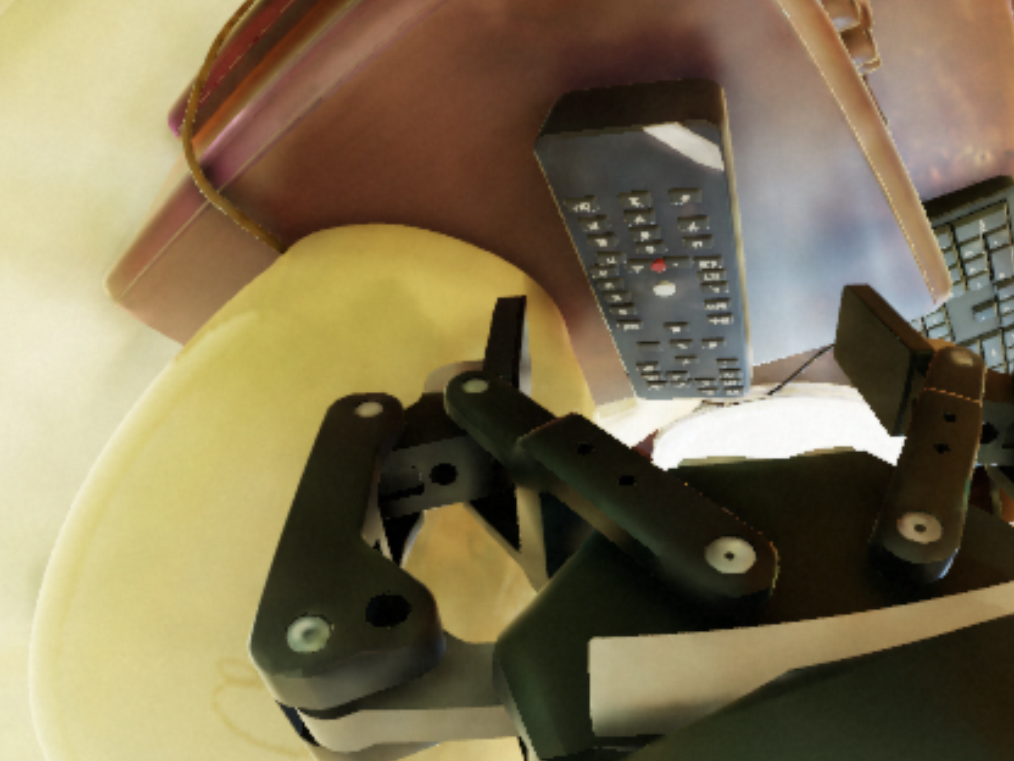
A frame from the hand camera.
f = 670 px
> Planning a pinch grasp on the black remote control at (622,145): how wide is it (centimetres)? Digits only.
5.3
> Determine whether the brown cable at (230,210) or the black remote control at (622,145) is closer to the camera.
black remote control
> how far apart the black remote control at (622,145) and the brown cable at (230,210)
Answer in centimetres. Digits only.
16.1
